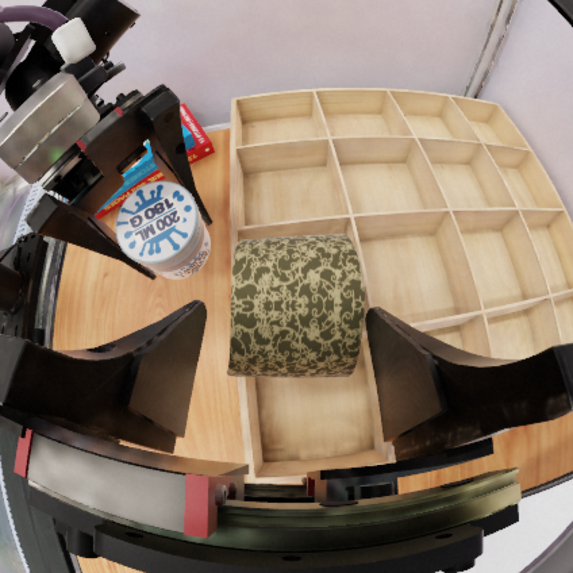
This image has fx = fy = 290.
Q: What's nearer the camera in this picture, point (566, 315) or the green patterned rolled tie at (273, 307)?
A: the green patterned rolled tie at (273, 307)
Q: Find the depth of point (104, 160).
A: about 0.143 m
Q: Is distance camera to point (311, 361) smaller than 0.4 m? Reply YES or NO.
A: YES
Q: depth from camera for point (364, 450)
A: about 0.231 m
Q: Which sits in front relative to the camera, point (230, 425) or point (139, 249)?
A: point (139, 249)
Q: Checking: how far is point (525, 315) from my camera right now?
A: about 0.260 m
